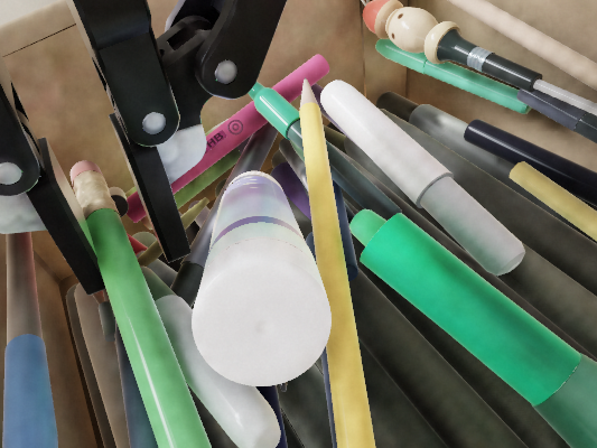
- farther one between point column 306, row 94 and the green highlighter at column 498, row 341: Point column 306, row 94.
- the white marker at column 482, row 243 range from camera: 4.7 inches.
- shallower of the novelty writing utensil at column 402, row 20 and the green pencil at column 157, row 358: The green pencil.
- the yellow pencil at column 346, row 386 observed depth: 3.7 inches.
- point column 448, row 370/point column 121, row 327 farther from lens: Point column 448, row 370.
- the glue stick at column 248, row 204 camera range: 4.4 inches.
- point column 295, row 296 distance to camera: 2.9 inches.
- camera depth of point column 175, row 248: 5.1 inches.
